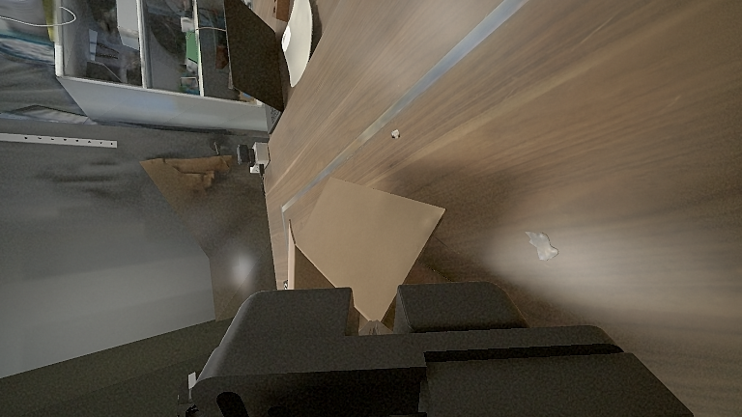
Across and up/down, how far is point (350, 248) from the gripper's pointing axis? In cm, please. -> 2.0 centimetres left, then 2.7 centimetres down.
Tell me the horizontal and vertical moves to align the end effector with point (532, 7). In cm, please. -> 14.0 centimetres right, then 18.6 centimetres up.
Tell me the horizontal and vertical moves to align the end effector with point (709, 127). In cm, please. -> 19.5 centimetres right, then 10.5 centimetres up.
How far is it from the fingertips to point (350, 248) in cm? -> 12.3 centimetres.
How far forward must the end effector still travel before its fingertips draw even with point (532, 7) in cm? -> 16.1 centimetres.
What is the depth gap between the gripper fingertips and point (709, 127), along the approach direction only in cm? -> 4.3 centimetres.
